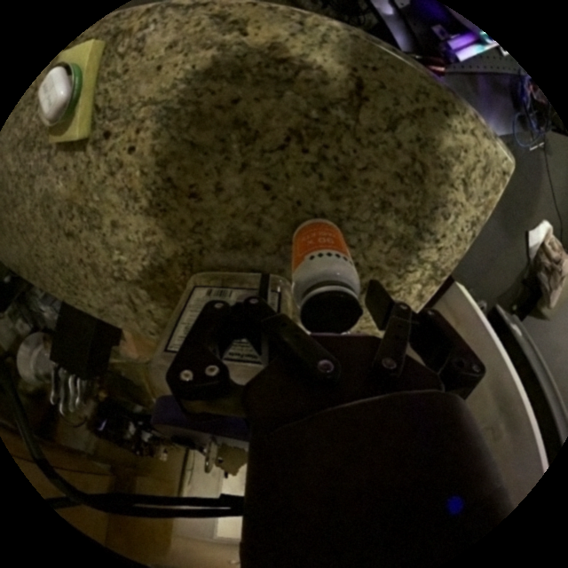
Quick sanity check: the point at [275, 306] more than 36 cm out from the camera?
nope

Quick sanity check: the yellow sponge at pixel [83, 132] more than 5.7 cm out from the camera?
yep

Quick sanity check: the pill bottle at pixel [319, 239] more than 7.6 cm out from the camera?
yep

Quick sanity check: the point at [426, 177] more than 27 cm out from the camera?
nope

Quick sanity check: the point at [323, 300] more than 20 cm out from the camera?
nope

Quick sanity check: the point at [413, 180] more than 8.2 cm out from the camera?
yep

